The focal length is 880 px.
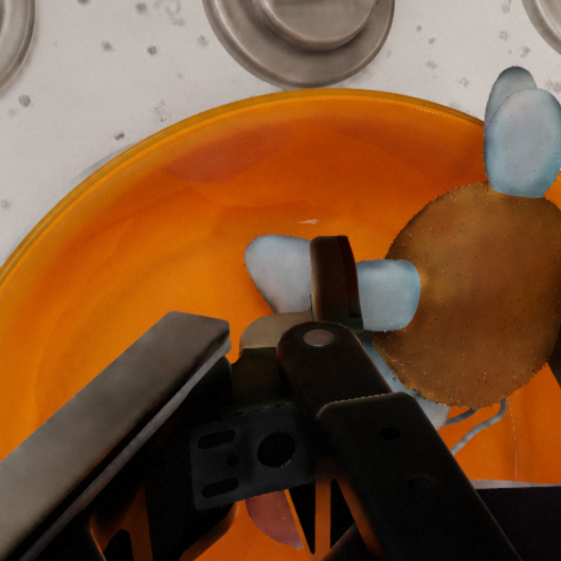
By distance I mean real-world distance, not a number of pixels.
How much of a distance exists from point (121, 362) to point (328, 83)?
0.14 meters

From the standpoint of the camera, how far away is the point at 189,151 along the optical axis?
163 mm

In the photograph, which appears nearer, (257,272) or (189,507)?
(189,507)

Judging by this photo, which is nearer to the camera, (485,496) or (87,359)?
(485,496)

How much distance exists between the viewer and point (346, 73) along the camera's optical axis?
23.0cm

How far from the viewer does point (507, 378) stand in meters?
0.16

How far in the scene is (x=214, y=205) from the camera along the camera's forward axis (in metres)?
0.19

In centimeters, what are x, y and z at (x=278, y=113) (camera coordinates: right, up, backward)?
(0.0, 3.2, -16.6)

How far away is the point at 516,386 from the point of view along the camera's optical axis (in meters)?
0.16

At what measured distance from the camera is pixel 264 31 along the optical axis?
22.2 cm

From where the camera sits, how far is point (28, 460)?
95mm

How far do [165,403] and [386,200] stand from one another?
0.10 metres

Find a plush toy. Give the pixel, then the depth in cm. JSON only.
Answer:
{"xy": [455, 330], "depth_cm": 15.1}

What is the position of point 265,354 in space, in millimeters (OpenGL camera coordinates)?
(-2, -11, -132)

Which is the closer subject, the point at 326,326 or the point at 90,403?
the point at 90,403

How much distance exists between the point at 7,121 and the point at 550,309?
131 millimetres

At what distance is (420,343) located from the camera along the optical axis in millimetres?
156

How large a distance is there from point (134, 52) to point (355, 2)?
0.06 meters
